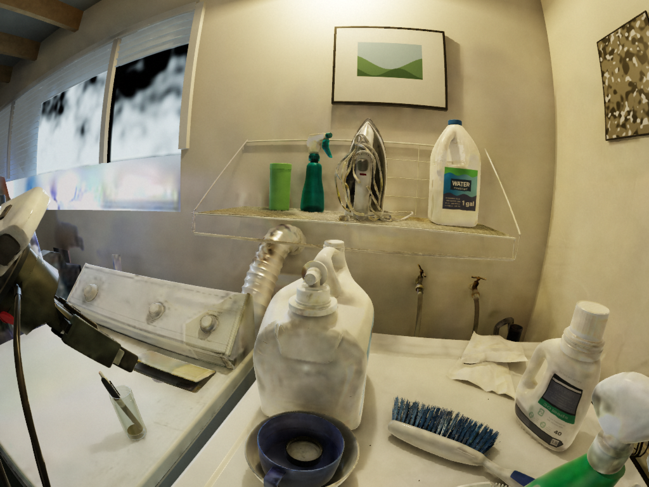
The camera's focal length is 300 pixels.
(1) Looking from the camera, how much further away is the light green tub located at x=281, y=173 than the clear cylindrical container located at x=128, y=412?
[a] 0.920 m
[b] 0.477 m
Solution: [b]
(2) Is the white bottle located at x=565, y=402 less than 0.2 m from the camera?
[a] No
[b] Yes
Solution: [a]
(3) Which is the closer of the two, the steam iron located at x=359, y=200 or the point at x=272, y=231?
[a] the point at x=272, y=231
[b] the steam iron located at x=359, y=200
Solution: [b]
(4) Estimate depth: the point at x=255, y=157.
[a] 3.290 m
[b] 0.980 m
[c] 1.795 m
Solution: [b]
